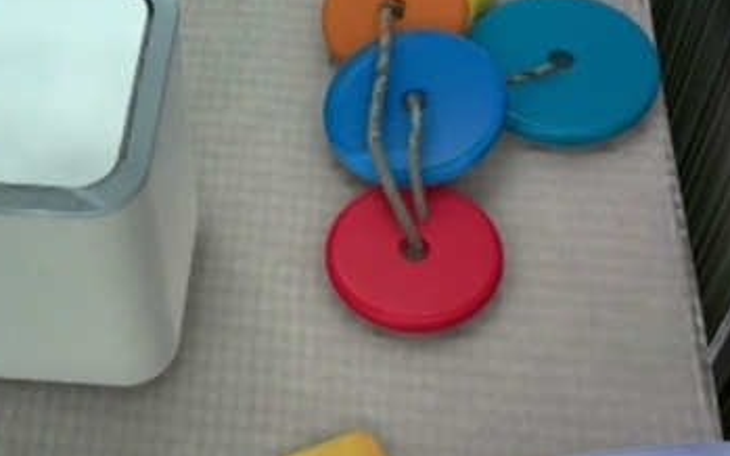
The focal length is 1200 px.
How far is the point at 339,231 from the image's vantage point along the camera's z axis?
0.656 m

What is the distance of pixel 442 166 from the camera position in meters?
0.665

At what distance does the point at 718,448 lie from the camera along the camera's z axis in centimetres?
52.2

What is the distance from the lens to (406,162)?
2.195ft

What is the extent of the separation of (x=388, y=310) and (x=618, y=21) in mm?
252

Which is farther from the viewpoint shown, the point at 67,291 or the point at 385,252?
the point at 385,252

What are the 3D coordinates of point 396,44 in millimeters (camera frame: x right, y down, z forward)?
(18, -106, 710)

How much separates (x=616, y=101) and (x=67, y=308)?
0.349m

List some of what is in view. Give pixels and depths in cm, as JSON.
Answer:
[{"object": "red disc", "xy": [452, 226], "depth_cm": 66.0}, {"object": "white bin", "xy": [26, 109], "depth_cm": 50.1}, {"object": "colourful discs", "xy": [561, 53], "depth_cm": 74.1}]

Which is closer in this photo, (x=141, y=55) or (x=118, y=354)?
(x=141, y=55)

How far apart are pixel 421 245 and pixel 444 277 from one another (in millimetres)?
26

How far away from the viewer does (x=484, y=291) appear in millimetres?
637

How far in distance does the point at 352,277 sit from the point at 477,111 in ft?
0.396

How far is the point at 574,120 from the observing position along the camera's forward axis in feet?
2.316

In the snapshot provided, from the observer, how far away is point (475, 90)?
686mm

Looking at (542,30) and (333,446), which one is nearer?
(333,446)

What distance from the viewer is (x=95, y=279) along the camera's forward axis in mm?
515

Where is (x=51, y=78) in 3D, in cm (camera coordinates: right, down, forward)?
(-13.5, -6.4, 51.2)
